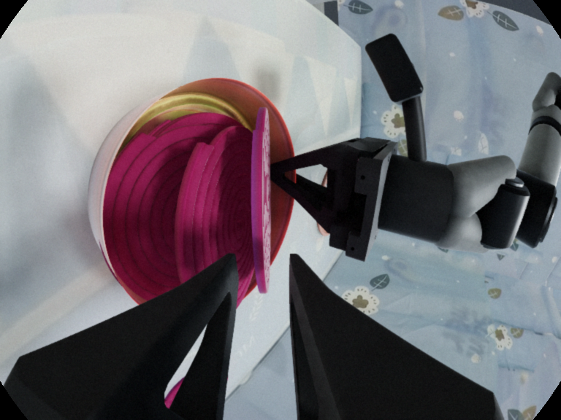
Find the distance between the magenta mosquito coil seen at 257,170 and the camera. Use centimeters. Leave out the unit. 8.8
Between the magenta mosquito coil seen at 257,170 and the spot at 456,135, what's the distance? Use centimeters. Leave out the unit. 56.8
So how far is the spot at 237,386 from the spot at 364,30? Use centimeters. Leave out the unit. 82.4
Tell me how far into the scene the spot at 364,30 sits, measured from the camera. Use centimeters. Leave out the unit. 42.2
